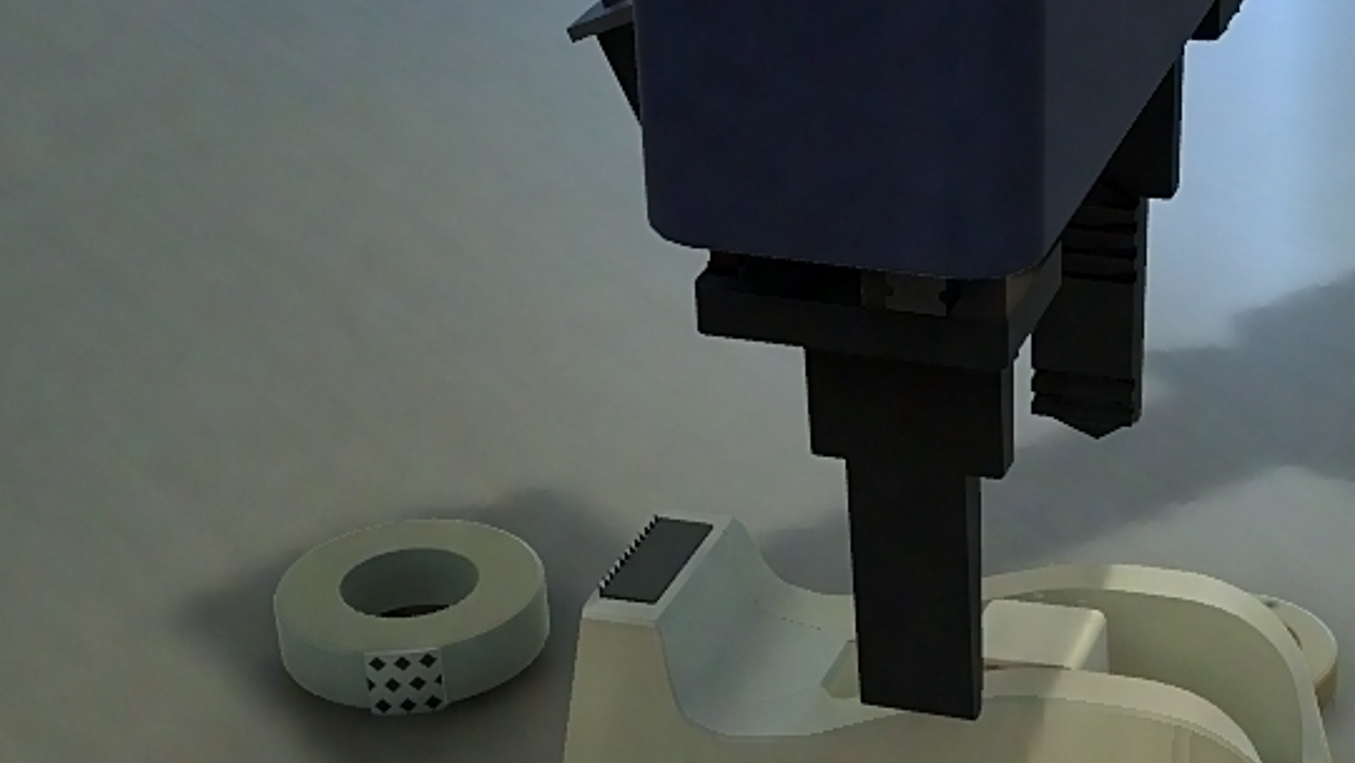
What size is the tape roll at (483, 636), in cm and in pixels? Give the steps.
True size ~ 4.6 cm
Opposite edges: (278, 636), (546, 597)
Apparent size = sqrt((546 - 278)**2 + (636 - 597)**2) = 271 px
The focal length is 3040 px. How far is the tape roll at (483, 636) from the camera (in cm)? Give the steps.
Distance = focal length * true size / apparent size = 3040 * 4.6 / 271 = 51.6 cm
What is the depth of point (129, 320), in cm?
65.7
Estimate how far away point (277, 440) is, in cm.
60.9
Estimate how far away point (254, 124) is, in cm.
75.5
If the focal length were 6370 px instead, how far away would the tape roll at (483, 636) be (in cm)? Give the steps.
Distance = focal length * true size / apparent size = 6370 * 4.6 / 271 = 108.1 cm
